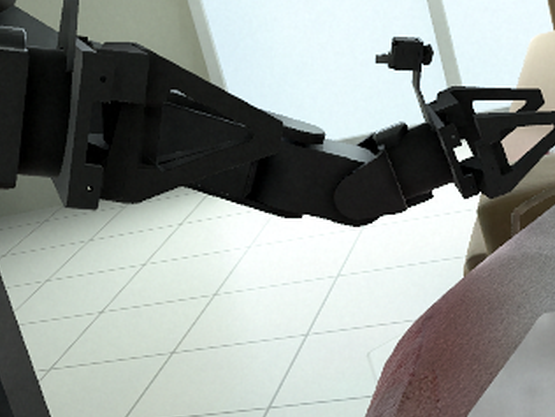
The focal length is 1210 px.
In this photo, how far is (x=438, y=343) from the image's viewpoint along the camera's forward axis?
84.4cm

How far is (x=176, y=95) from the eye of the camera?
1.03 meters

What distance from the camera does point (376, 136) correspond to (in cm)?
103.5

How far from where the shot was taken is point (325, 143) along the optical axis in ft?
3.44

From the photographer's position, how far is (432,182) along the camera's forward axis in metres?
1.03

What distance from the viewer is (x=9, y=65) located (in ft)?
1.58

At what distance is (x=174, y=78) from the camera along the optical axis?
1.710ft

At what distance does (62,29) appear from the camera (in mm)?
530

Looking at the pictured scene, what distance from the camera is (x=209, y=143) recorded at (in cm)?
102.5
